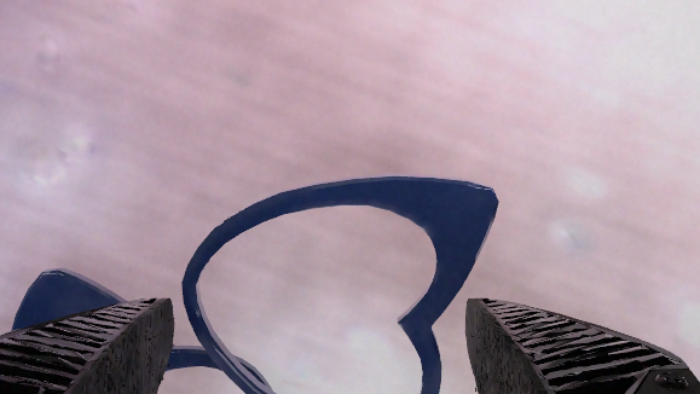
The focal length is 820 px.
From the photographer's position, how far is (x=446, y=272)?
0.162 metres

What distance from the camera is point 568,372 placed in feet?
0.429

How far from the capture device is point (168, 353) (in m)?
0.177

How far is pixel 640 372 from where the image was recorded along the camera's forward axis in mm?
131

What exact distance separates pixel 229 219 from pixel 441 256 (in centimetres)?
4.4

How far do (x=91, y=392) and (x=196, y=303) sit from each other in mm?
47

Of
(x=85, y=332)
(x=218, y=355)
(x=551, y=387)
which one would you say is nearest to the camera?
(x=551, y=387)

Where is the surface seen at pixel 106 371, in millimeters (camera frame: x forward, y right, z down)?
(136, -40, 29)

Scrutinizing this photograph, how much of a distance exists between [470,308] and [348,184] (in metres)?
0.042

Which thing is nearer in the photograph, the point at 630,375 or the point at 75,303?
the point at 630,375

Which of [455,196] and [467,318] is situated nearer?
[455,196]

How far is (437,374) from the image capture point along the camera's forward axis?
17.4 cm

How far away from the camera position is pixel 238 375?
0.587 ft

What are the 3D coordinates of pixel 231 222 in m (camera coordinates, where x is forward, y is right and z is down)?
(0.166, -0.024, 0.005)

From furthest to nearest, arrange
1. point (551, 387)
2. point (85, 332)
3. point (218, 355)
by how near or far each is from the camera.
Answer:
point (218, 355), point (85, 332), point (551, 387)

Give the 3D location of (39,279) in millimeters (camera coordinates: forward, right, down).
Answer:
(182, -69, 18)

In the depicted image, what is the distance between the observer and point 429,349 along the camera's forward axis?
172 millimetres

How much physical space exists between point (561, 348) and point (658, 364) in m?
0.016

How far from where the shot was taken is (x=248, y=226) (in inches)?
6.53

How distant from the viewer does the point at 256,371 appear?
205 millimetres

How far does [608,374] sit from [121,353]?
8.2cm

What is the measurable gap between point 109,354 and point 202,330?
41 millimetres
